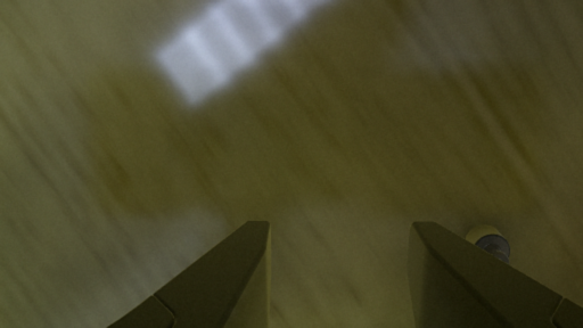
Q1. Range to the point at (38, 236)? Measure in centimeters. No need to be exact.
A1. Approx. 15 cm

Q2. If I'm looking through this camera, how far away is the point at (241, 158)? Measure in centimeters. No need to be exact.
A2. Approx. 15 cm

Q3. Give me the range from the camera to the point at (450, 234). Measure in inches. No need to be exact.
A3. Approx. 4 in

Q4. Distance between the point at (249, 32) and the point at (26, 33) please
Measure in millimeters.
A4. Approx. 50 mm

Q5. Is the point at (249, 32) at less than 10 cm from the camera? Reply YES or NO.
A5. NO

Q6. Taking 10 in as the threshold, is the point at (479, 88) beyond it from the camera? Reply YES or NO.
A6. NO

